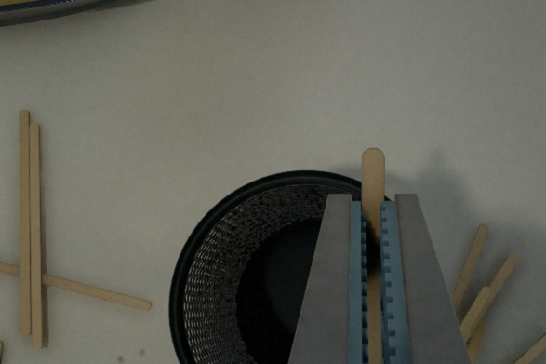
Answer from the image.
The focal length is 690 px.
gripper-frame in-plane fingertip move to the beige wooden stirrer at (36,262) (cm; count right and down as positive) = (-15.5, 10.3)
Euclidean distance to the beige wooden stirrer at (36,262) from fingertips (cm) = 23.6
